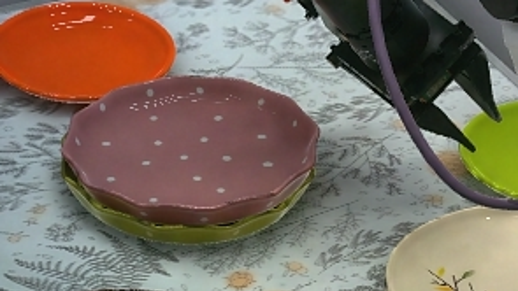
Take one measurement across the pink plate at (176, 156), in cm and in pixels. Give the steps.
Actual span ~ 19.4 cm
Opposite edges: (61, 150), (315, 150)
Span in pixels = 315 - 61 = 254 px
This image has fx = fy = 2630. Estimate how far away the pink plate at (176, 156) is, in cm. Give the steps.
Depth = focal length * actual span / span in pixels = 2630 * 19.4 / 254 = 200.9 cm
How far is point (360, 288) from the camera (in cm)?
197.3
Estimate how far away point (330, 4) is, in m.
1.89
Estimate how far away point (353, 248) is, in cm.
201.3
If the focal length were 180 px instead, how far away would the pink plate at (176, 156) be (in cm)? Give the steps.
Depth = focal length * actual span / span in pixels = 180 * 19.4 / 254 = 13.7 cm
